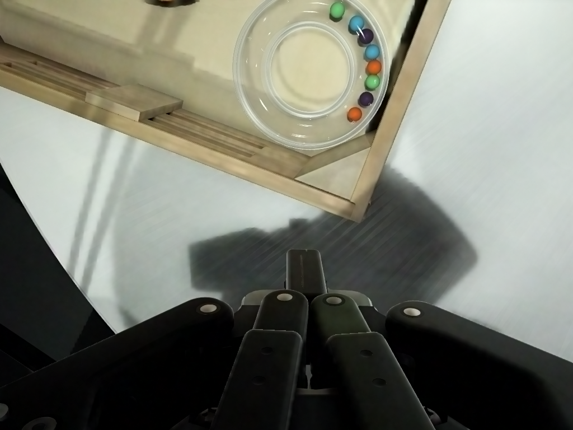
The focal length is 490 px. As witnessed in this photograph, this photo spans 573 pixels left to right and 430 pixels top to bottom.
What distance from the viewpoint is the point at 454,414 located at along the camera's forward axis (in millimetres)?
116

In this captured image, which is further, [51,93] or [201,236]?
[201,236]

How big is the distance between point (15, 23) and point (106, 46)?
6.1cm

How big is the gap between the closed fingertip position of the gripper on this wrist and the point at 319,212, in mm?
133

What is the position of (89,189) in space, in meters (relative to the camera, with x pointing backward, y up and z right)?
(-0.333, 0.017, -0.133)

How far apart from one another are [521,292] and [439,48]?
5.80 inches

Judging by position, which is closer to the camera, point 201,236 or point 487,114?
point 487,114

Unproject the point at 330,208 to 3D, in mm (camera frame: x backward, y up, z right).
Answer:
(-240, 3, 22)

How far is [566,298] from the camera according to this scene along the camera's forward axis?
11.15 inches

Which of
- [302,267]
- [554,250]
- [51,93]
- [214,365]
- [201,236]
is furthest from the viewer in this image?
[201,236]

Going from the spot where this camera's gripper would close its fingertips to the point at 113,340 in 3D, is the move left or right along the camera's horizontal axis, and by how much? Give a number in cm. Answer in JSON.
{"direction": "left", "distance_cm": 4.2}

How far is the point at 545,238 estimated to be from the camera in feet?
0.90

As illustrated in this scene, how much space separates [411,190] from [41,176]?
246 mm

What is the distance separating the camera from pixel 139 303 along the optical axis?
35.4cm

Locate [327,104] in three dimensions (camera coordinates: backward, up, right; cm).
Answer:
(-27.5, 6.2, 2.3)

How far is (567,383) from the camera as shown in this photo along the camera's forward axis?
0.301 ft

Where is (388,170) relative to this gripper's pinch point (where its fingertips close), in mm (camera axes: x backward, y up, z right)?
(-112, 48, 53)

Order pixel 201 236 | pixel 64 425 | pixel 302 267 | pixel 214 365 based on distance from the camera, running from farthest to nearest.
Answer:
pixel 201 236 → pixel 302 267 → pixel 214 365 → pixel 64 425

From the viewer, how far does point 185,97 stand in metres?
0.29

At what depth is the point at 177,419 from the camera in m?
0.12

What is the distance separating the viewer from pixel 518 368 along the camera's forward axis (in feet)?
0.32

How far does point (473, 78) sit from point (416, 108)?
0.03 metres

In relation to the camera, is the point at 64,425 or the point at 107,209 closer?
the point at 64,425

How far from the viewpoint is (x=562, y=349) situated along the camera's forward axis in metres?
0.29

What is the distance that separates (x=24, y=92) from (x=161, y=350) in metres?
0.21

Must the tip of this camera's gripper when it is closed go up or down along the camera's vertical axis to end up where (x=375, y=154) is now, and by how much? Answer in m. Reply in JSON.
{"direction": "up", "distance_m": 0.050}

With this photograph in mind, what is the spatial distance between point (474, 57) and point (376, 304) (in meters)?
0.15
